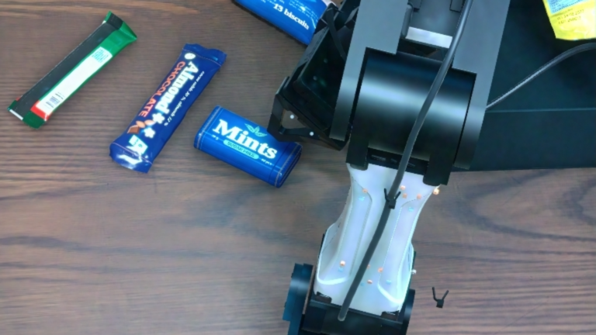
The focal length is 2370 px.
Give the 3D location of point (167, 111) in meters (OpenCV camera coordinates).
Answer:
(-0.107, -0.046, 1.943)

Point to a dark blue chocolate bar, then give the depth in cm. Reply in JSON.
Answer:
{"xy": [190, 70], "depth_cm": 197.1}

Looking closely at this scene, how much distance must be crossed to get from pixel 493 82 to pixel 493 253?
0.18 meters

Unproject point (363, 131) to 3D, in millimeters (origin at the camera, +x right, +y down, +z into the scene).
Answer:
(40, -22, 1453)

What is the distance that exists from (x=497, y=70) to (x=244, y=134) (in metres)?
0.25

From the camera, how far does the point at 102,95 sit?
6.440 ft

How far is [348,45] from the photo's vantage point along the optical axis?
1.78 meters

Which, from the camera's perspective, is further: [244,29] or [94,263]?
[244,29]

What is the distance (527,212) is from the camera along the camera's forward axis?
76.67 inches

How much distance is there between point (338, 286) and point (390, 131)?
21.3cm

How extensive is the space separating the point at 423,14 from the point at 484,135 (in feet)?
1.48

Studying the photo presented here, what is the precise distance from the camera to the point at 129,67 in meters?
1.99

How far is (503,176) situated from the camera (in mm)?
1968

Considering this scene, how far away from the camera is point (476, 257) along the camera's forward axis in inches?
75.27

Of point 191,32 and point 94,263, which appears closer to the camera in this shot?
point 94,263

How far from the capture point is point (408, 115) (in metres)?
1.44

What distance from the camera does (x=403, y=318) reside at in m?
1.66

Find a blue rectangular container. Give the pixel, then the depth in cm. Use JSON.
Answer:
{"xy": [224, 125], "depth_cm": 193.3}
